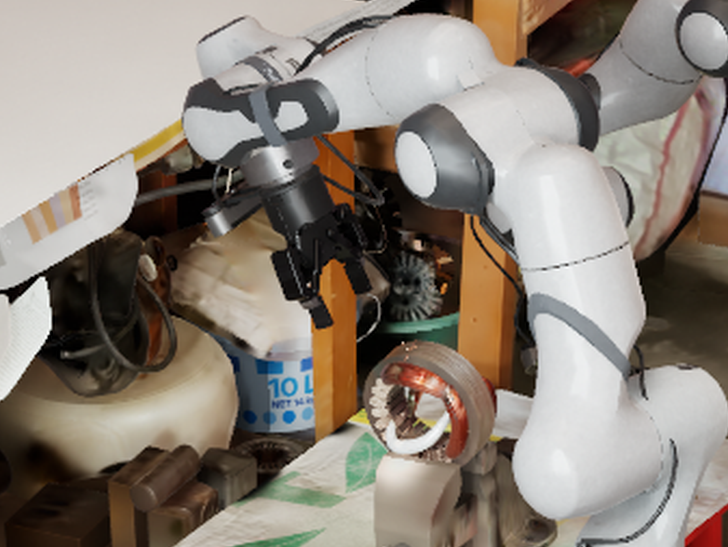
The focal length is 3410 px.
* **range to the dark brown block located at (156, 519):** 4.11 metres
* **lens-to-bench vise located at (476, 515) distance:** 3.94 metres
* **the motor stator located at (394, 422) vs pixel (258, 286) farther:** Pixel (258, 286)
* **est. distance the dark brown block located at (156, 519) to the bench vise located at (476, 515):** 0.42 metres
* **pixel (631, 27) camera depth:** 3.93 metres
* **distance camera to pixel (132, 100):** 3.97 metres
